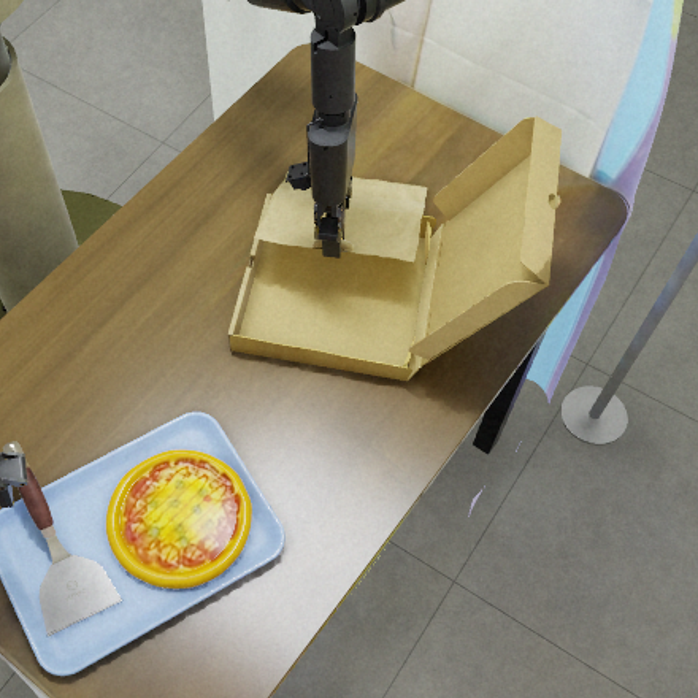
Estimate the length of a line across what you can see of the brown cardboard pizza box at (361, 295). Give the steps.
True span ≈ 44.0 cm
Opposite edges: (235, 352), (556, 209)
Span in pixels = √((556 - 235)² + (352 - 209)²) = 351 px
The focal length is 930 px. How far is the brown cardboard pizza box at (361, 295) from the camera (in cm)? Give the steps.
Depth = focal length × true span / span in pixels = 930 × 44.0 / 351 = 116.6 cm
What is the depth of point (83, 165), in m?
2.393
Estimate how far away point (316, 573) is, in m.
1.086
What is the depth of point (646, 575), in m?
1.824
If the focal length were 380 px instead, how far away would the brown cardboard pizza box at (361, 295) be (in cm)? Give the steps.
Depth = focal length × true span / span in pixels = 380 × 44.0 / 351 = 47.6 cm
